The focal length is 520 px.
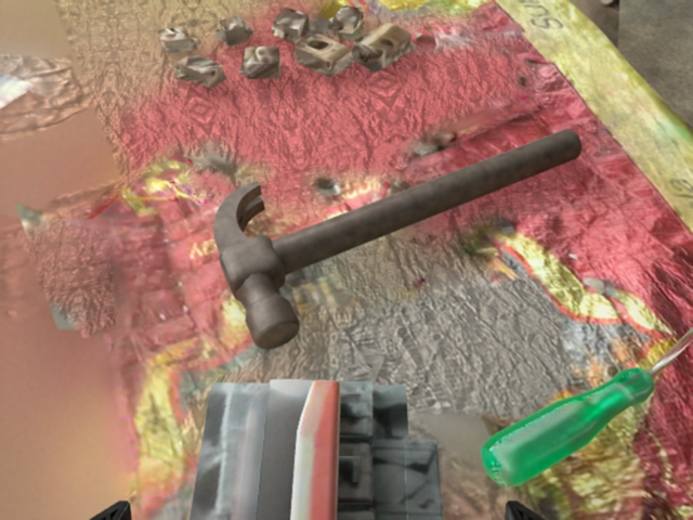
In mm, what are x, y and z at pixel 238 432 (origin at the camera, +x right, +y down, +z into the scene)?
(-46, 73, 220)

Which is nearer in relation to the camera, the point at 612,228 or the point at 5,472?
the point at 5,472

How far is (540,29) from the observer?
17.19 inches

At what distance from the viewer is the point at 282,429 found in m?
0.214

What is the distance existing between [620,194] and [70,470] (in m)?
0.368

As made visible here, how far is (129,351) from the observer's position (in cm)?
29.6

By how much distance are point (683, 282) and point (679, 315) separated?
0.025 m

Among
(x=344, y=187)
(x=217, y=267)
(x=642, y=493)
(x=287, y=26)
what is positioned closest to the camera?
(x=642, y=493)

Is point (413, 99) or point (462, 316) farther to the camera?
point (413, 99)

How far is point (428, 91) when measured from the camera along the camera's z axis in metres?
0.411

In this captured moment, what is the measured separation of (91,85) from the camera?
1.386ft

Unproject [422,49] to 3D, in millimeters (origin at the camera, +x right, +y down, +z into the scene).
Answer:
(65, -179, 440)

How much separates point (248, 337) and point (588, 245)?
21.9 cm

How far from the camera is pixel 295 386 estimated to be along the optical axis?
0.224 meters

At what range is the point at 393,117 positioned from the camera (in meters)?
0.397

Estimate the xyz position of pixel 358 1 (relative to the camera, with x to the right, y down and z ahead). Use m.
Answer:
(0.011, -0.238, 0.475)

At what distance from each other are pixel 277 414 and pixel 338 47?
0.313m

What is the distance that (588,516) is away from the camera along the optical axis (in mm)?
248

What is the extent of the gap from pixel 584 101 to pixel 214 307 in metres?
0.313

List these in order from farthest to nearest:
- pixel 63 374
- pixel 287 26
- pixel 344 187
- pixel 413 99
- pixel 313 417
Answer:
pixel 287 26 > pixel 413 99 > pixel 344 187 > pixel 63 374 > pixel 313 417

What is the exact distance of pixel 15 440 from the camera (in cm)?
27.0

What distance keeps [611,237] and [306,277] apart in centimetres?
19.5

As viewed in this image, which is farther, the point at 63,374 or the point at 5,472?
the point at 63,374
